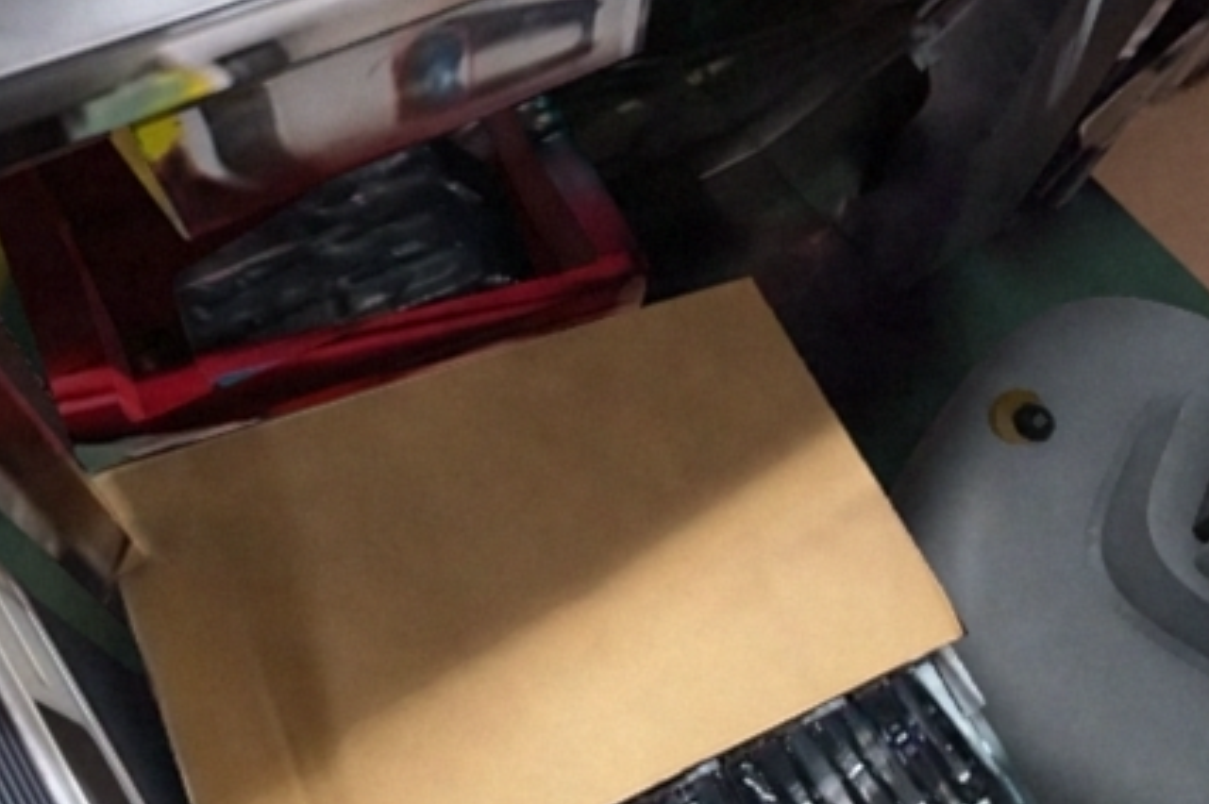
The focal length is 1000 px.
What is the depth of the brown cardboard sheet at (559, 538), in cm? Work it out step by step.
Real size ≈ 49.3 cm
Opposite edges: (167, 731), (829, 407)
Apparent size = √((829 - 167)² + (731 - 407)²) = 737 px
Depth = focal length · real size / apparent size = 1000 · 49.3 / 737 = 66.9 cm
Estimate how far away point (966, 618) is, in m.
0.829
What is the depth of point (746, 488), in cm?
73.0
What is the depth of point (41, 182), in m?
0.772
